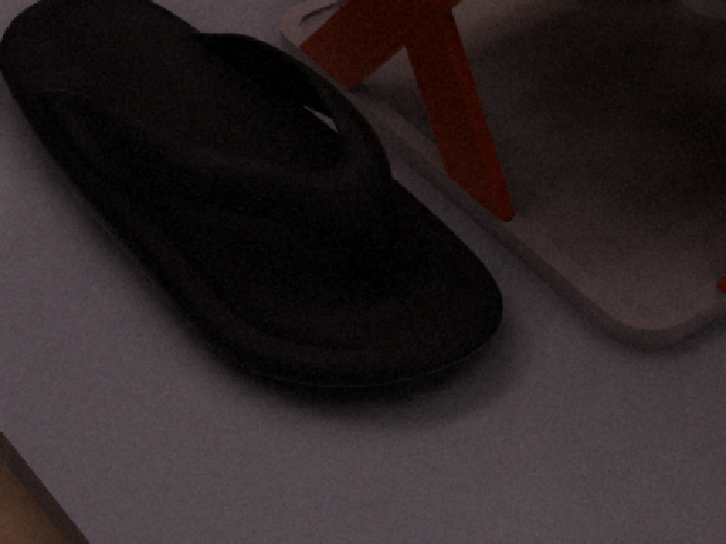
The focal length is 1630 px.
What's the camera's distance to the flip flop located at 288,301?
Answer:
64 centimetres
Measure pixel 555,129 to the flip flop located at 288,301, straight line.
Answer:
17 centimetres
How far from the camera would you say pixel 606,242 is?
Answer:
69 centimetres
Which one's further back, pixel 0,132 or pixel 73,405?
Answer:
Pixel 0,132
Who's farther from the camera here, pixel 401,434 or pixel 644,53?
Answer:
Pixel 644,53
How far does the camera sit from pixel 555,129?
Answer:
74 centimetres
